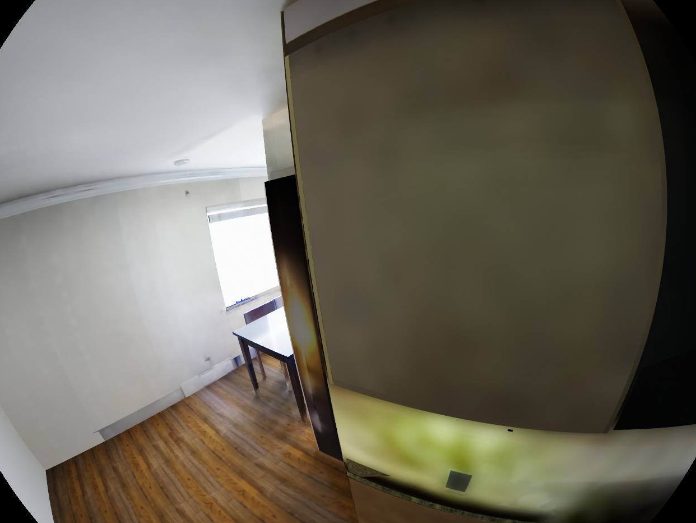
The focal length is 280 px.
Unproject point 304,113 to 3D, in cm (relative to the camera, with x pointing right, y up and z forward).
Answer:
(-9.9, 33.7, 56.5)

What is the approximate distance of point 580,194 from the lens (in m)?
0.321

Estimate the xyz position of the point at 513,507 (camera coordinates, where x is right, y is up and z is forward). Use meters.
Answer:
(0.502, -0.741, 0.498)

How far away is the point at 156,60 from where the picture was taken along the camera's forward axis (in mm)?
563

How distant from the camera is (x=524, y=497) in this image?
473mm

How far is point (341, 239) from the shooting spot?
59.8 centimetres

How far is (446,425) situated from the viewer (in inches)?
22.43

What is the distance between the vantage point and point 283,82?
100.8 cm

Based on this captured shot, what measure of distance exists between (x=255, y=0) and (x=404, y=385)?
1018 millimetres

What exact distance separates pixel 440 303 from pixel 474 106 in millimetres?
363

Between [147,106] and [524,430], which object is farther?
[147,106]

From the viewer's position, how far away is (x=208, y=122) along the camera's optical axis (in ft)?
4.225

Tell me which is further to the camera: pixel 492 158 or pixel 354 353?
pixel 354 353

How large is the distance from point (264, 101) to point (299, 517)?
2.502m

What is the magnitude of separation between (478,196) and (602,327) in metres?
0.335

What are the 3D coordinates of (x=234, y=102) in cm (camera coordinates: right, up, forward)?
(-54.9, 76.9, 112.1)

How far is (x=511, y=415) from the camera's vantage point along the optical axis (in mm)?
468

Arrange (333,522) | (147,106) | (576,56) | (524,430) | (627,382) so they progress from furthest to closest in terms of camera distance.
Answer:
(333,522) > (147,106) > (524,430) > (627,382) > (576,56)

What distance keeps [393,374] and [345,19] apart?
820 mm

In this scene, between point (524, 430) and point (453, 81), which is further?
point (524, 430)

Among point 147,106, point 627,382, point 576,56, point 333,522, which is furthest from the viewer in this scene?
point 333,522

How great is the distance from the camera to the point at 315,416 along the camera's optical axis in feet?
5.779

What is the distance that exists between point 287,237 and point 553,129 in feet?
4.234
